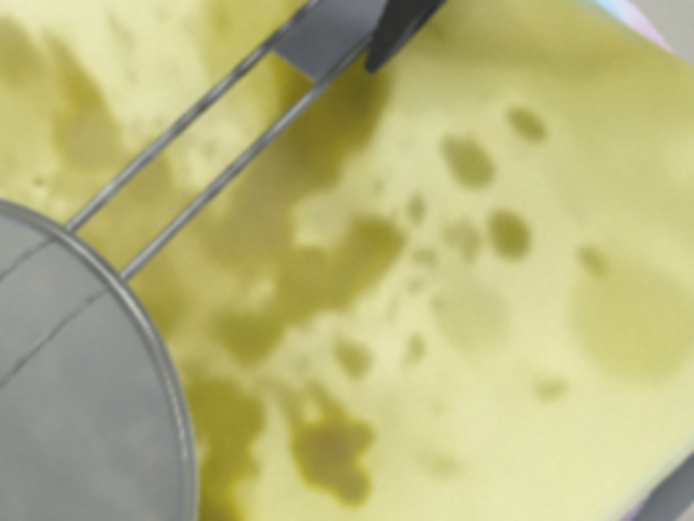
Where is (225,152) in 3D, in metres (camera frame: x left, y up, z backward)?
(0.048, 0.039, -0.251)

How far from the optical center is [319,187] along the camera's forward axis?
0.251 meters

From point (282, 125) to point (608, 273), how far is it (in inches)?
4.55

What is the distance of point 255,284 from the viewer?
24.1 centimetres

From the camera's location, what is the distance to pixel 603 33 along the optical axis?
254 mm

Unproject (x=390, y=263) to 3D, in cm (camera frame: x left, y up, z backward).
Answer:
(-1.1, -0.3, -24.6)

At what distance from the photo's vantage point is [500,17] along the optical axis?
257mm

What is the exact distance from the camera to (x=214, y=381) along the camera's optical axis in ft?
0.757

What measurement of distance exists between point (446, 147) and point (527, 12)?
52 mm

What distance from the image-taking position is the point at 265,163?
0.252 meters

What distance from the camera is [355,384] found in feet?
0.771

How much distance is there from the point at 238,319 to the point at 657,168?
0.144 metres

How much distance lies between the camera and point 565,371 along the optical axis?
23.1 centimetres

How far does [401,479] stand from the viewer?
222mm

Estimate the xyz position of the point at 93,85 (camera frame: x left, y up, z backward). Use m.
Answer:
(0.098, 0.065, -0.249)

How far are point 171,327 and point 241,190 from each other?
0.186 ft
